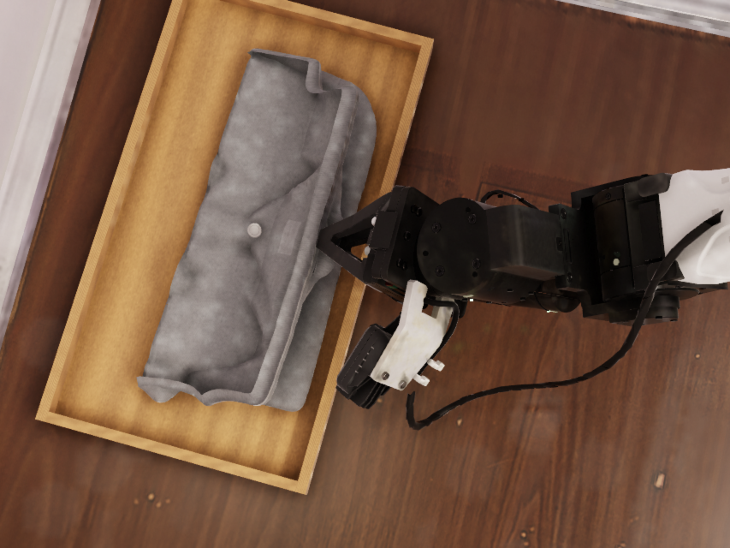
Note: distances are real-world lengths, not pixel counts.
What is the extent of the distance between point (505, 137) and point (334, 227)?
18.3cm

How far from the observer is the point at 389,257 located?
2.596 ft

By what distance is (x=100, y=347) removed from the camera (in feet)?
3.076

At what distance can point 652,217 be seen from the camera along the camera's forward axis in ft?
2.299

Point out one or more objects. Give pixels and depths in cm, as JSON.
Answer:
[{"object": "wooden tray", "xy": [329, 18], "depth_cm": 96.8}, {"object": "gray folded shirt", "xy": [218, 351], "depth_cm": 91.5}]

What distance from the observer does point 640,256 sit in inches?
27.98

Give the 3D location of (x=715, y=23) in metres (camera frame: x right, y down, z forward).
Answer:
(0.303, -0.216, 1.042)

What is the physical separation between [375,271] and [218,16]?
1.016ft

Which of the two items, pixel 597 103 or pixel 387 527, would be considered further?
pixel 597 103

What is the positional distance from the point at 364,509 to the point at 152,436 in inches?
6.69

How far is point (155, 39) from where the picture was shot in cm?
99.3

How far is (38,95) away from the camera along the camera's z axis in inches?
39.38

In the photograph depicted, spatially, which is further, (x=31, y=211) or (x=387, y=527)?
(x=31, y=211)

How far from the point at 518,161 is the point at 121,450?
1.264 ft

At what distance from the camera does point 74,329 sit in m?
0.923

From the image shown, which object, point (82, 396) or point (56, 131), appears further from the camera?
point (56, 131)

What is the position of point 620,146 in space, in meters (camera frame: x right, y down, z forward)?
(0.205, -0.102, 0.972)

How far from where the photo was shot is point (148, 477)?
3.041 ft
